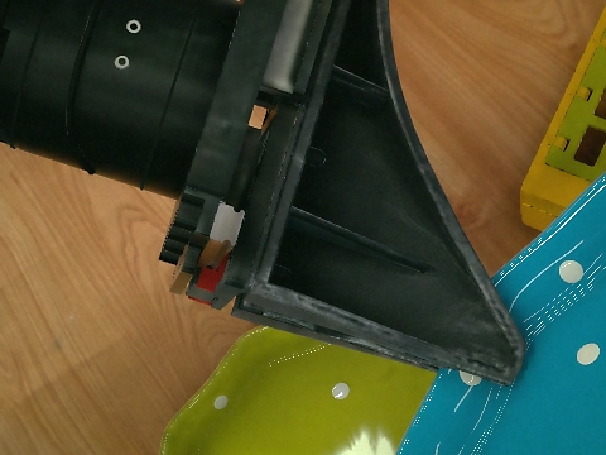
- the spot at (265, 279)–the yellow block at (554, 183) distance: 273 millimeters
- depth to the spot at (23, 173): 680 millimeters
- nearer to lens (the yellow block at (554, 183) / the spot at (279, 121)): The spot at (279, 121)
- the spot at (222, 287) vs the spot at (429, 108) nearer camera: The spot at (222, 287)
